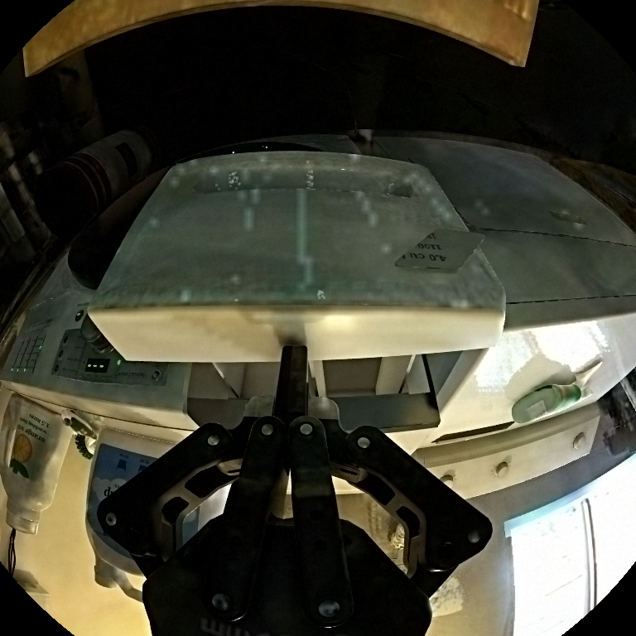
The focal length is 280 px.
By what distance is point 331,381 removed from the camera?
401 mm

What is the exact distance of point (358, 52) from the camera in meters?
0.622

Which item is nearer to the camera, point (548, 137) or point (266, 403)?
point (266, 403)

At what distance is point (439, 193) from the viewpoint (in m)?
0.171

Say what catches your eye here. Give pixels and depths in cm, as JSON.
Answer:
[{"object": "green bottle", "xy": [561, 399], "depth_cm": 33.3}, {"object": "white detergent bottle", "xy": [45, 445], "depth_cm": 24.4}]

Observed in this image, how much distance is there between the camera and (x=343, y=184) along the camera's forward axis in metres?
0.180

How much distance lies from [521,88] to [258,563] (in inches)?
55.03

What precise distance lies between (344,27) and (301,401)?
1.100 meters

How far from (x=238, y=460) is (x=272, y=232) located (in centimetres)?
10.5

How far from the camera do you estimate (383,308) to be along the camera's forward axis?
10.8 cm

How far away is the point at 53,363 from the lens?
0.233 metres

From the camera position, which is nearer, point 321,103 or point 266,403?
point 266,403

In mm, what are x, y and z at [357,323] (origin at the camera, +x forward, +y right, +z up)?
(113, 16, -2)

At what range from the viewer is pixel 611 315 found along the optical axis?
0.793 feet

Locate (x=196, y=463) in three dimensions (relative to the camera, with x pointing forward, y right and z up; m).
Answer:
(0.074, -0.039, -0.046)

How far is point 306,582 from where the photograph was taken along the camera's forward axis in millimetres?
45

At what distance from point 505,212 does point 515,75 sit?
0.868 m

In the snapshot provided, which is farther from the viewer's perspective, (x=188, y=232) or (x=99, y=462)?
(x=99, y=462)
